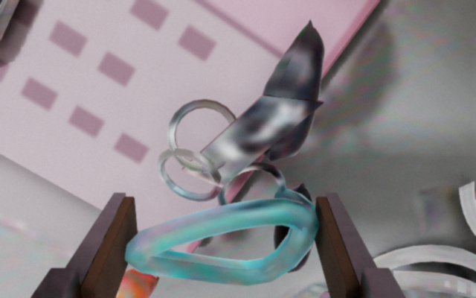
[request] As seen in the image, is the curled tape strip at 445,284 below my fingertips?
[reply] Yes
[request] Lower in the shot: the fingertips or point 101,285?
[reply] Point 101,285
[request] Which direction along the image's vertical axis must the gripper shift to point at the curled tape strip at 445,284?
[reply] Down
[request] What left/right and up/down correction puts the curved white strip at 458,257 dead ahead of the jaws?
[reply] 106 mm to the right, then 50 mm down
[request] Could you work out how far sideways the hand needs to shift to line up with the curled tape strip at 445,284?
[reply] 97 mm to the right
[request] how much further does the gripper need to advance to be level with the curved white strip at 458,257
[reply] Around 51 mm
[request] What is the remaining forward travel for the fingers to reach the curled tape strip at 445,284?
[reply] Around 41 mm
